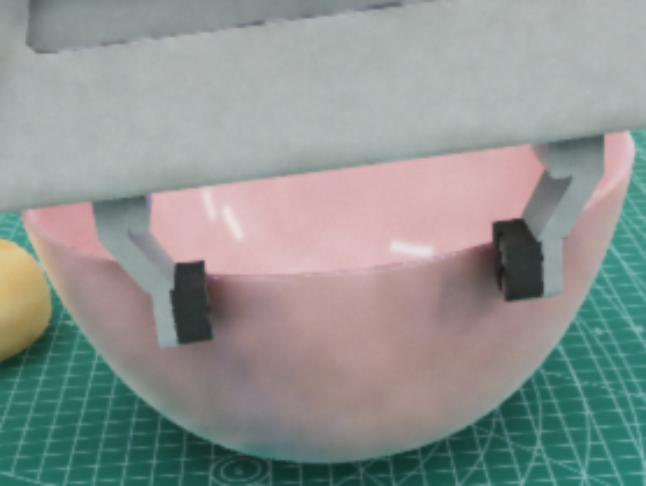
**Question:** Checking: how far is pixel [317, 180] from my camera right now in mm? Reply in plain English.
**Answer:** Judging by eye, pixel [317, 180] is 554 mm from the camera.

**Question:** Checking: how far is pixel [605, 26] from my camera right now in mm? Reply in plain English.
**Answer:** Judging by eye, pixel [605, 26] is 327 mm from the camera.

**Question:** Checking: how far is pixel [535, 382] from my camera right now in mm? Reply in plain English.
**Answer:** Judging by eye, pixel [535, 382] is 496 mm from the camera.

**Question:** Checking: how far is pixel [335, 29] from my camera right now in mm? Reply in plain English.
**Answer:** Judging by eye, pixel [335, 29] is 321 mm from the camera.

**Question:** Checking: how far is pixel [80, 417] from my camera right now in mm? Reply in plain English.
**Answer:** Judging by eye, pixel [80, 417] is 496 mm from the camera.

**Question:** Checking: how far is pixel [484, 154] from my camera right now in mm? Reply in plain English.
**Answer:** Judging by eye, pixel [484, 154] is 530 mm from the camera.

